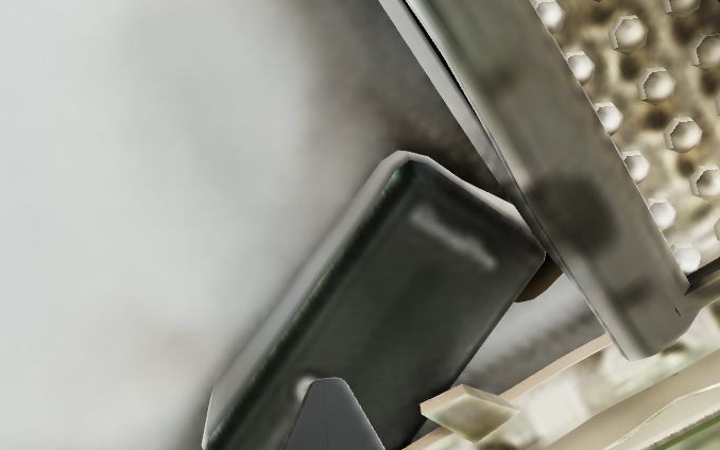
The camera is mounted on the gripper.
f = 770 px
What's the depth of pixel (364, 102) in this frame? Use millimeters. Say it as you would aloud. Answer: one hundred fifty-eight millimetres
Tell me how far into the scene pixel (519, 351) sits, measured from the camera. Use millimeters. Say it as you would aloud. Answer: one hundred seventy-seven millimetres
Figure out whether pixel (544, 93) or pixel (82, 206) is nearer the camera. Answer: pixel (544, 93)
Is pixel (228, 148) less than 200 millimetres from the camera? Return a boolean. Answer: true
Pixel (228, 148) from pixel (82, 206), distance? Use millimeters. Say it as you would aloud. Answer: thirty-three millimetres
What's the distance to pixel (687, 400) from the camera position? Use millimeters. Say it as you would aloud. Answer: one hundred fifty-six millimetres
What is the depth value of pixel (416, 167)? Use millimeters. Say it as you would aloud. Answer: one hundred forty millimetres
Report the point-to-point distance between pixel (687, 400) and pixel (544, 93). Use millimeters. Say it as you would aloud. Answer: eighty-nine millimetres
